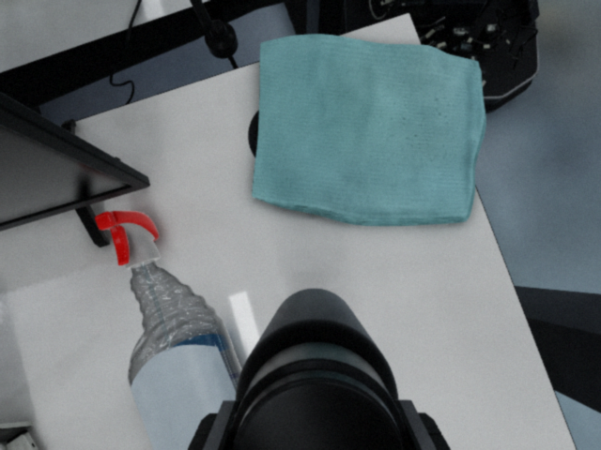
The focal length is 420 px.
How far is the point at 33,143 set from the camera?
27.6cm

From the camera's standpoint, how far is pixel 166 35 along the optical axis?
28.52 inches

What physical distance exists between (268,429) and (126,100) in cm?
136.8

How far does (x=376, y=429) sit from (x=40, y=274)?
47.3cm

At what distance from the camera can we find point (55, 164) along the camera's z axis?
1.055 feet

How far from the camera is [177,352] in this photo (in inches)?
15.87

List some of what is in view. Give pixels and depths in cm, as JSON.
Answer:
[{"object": "teal towel", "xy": [335, 94], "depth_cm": 48.4}]

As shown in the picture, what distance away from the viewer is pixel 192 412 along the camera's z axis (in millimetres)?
398

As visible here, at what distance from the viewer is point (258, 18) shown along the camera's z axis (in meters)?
1.334

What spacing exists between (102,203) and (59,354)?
0.176m

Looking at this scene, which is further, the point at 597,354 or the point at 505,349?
the point at 597,354

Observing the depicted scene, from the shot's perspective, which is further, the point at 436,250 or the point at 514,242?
the point at 514,242

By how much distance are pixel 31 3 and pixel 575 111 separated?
1407 millimetres

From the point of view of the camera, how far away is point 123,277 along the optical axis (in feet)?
1.580

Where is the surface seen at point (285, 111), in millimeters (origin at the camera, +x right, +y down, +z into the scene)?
(-17, -130, 479)

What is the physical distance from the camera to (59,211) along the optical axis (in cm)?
44.0

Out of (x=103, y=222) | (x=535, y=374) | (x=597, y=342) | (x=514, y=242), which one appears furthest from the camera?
(x=514, y=242)

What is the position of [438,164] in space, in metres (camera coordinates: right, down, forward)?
(0.154, -0.068, 0.471)
